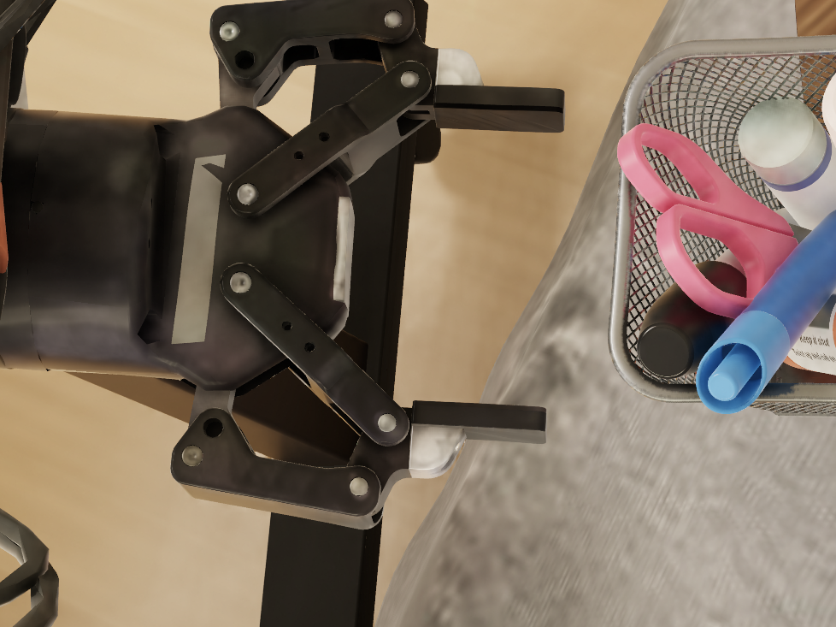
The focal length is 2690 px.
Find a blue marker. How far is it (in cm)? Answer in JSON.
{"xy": [732, 357], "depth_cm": 68.2}
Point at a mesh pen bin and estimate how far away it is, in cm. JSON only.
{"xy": [714, 48], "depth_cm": 72.0}
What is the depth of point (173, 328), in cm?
75.8
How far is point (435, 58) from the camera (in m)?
0.775
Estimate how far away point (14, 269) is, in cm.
74.0
